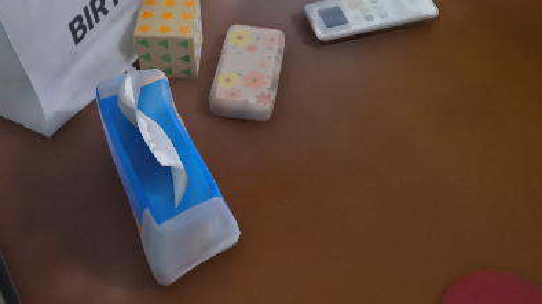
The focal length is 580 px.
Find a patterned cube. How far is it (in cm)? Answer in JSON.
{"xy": [169, 44], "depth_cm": 51.7}
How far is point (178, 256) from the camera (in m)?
0.385
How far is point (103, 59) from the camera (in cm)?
51.7
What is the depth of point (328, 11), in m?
0.593
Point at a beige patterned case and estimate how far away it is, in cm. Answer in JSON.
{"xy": [235, 85], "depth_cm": 51.9}
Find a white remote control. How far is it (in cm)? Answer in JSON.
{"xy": [369, 14], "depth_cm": 59.1}
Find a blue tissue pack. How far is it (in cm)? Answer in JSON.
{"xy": [135, 117], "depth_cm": 38.2}
